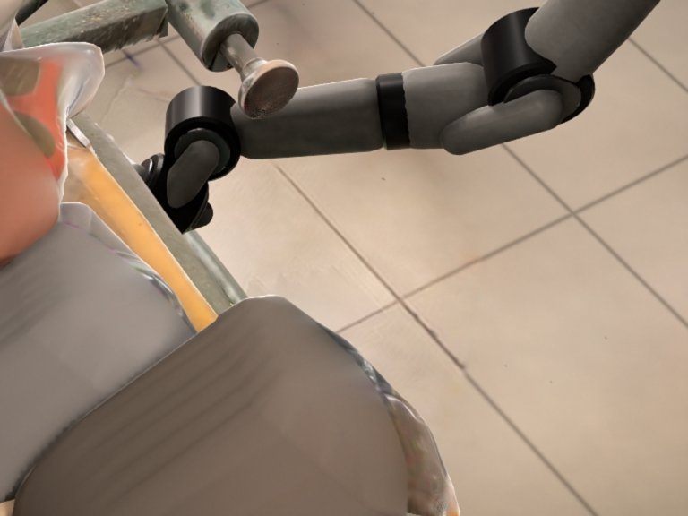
Input: Which one is more distant from the lens: the point at 253,408 or the metal shaft at 277,78?
Output: The metal shaft at 277,78.
Input: Which is more close to camera, the point at 56,264 or the point at 188,38?
Output: The point at 56,264.
Input: From the camera's point of view, is the point at 181,469 or the point at 198,266 farther away?
Output: The point at 198,266.
Input: Find the distance between the point at 99,324 and the camera.
Output: Approximately 1.23 m.
